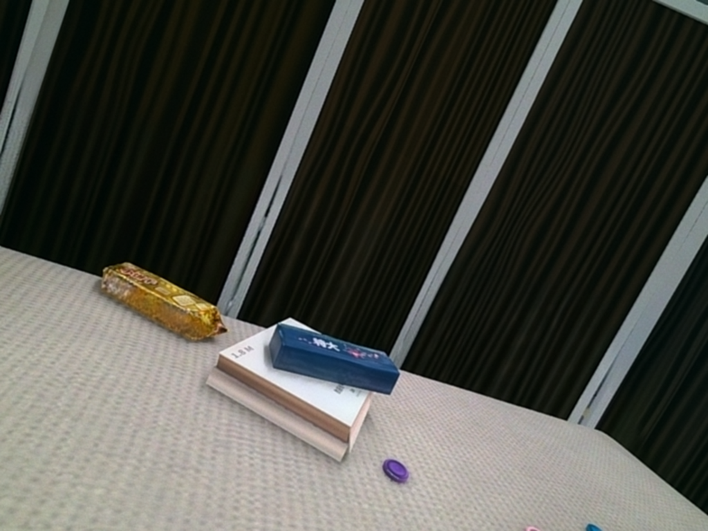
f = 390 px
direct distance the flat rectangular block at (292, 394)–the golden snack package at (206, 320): 18.0 cm
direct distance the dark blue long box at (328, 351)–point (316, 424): 9.0 cm
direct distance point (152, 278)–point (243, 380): 23.1 cm
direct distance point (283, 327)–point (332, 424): 13.6 cm
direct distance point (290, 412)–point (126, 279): 29.5 cm
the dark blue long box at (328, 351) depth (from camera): 47.5 cm
